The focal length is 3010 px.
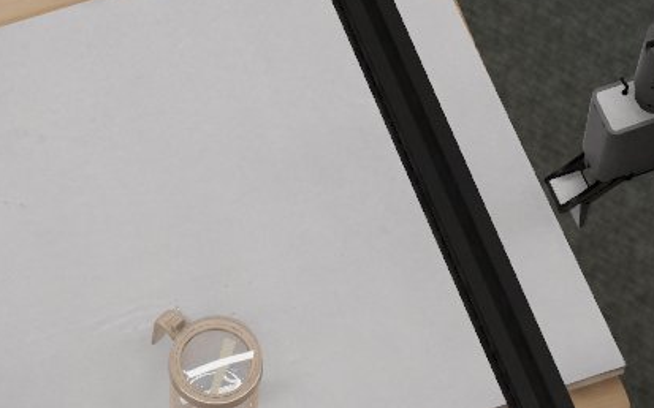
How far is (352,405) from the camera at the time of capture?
267.1 centimetres

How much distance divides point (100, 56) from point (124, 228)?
179mm

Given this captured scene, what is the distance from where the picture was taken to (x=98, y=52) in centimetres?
280.9

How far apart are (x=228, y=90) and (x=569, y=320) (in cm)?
38.4

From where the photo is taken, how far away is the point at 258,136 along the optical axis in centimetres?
278.0

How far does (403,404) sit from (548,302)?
167 millimetres

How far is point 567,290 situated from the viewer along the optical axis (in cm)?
273.0

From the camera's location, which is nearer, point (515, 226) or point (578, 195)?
point (578, 195)

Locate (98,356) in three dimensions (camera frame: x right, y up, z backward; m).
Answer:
(-0.203, -0.136, -2.678)

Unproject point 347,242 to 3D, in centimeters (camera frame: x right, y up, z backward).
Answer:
(1.9, -3.5, -273.9)

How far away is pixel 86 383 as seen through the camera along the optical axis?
2667 millimetres

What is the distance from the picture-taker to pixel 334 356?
8.825 feet

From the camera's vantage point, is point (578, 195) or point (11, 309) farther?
point (11, 309)

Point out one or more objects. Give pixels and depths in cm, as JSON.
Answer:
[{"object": "clear jar", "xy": [220, 389], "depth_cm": 254.8}]

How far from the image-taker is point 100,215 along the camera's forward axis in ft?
8.981

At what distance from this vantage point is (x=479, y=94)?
281.1 cm

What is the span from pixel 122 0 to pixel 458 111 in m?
0.333

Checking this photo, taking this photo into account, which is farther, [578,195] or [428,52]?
[428,52]
